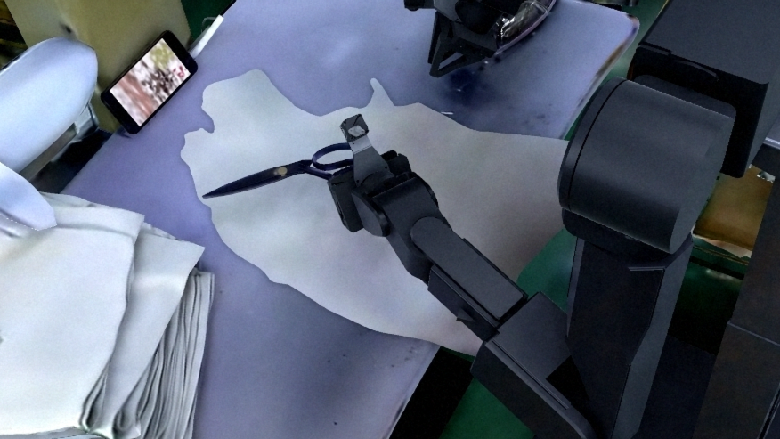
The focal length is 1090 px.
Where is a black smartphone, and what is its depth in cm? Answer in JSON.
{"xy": [148, 72], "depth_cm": 166.8}
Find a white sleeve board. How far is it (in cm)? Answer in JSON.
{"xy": [42, 91], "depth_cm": 150.4}
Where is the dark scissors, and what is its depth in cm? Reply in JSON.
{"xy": [293, 168], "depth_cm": 146.5}
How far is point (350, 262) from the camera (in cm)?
147.7
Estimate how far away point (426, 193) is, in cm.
126.8
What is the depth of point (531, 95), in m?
1.62
